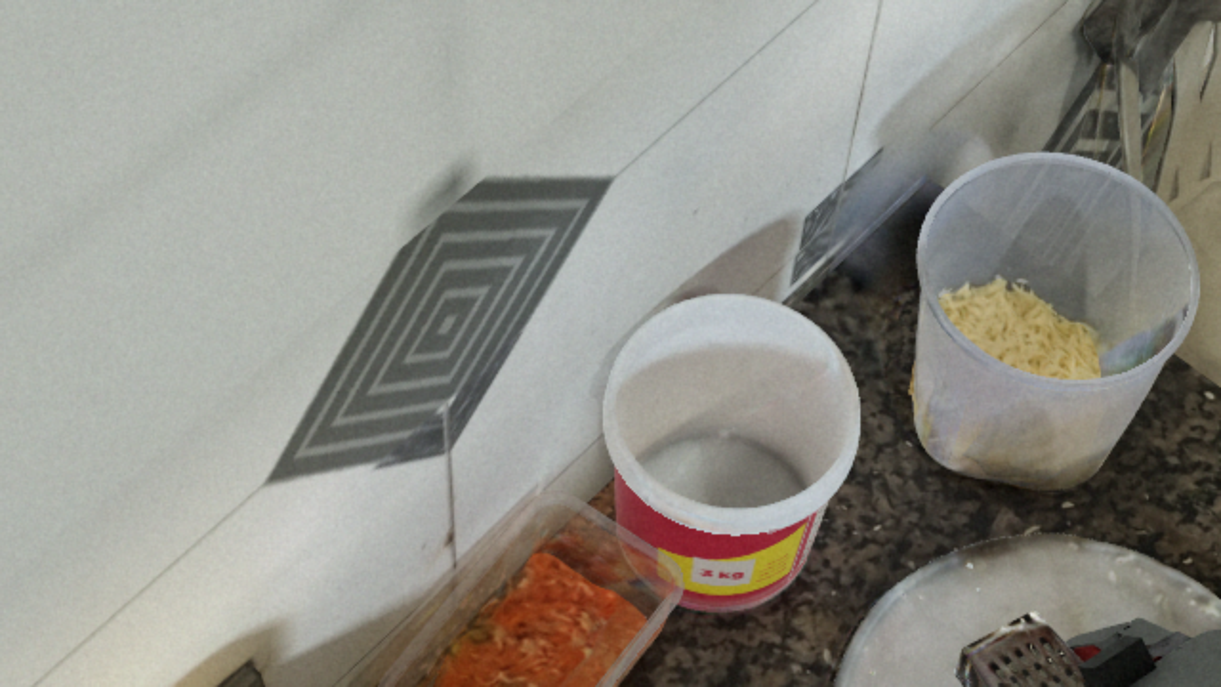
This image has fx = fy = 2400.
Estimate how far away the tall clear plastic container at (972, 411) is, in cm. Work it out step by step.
Real span: about 25.9 cm
Edge pixels: (1052, 490), (1062, 152)
Apparent span = sqrt((1062 - 1052)^2 + (490 - 152)^2) = 338 px
Distance from the camera = focal length * real span / apparent span = 2400 * 25.9 / 338 = 183.9 cm
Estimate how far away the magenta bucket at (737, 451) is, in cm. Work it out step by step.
Real span: about 24.0 cm
Edge pixels: (731, 293), (731, 610)
Apparent span = 610 - 293 = 317 px
Distance from the camera = focal length * real span / apparent span = 2400 * 24.0 / 317 = 181.7 cm
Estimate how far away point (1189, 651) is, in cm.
157.2
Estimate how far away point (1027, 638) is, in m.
1.717
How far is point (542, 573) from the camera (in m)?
1.793
